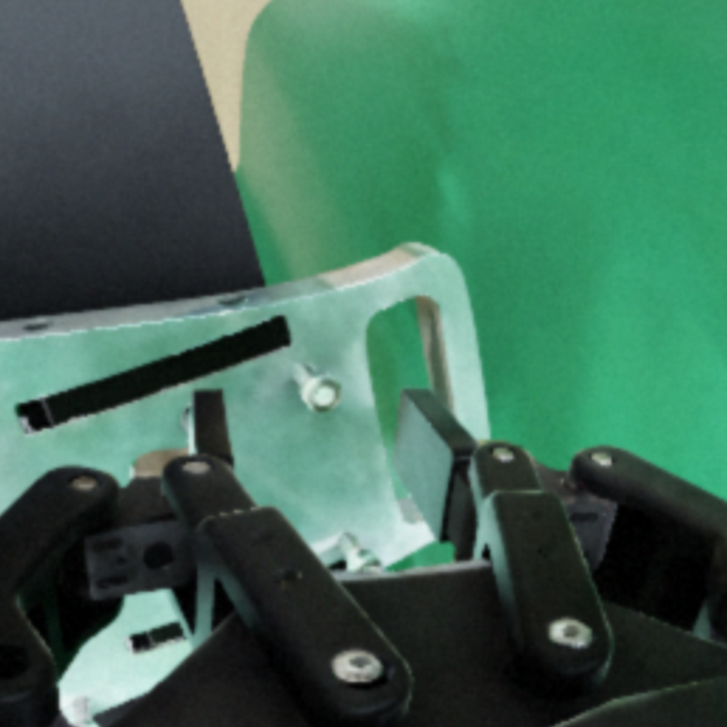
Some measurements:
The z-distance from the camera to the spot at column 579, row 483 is 13 cm.
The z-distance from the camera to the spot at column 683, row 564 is 12 cm.
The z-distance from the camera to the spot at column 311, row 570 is 9 cm.
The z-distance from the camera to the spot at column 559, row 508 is 11 cm.
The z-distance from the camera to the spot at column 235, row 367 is 24 cm.
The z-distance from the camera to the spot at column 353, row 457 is 27 cm.
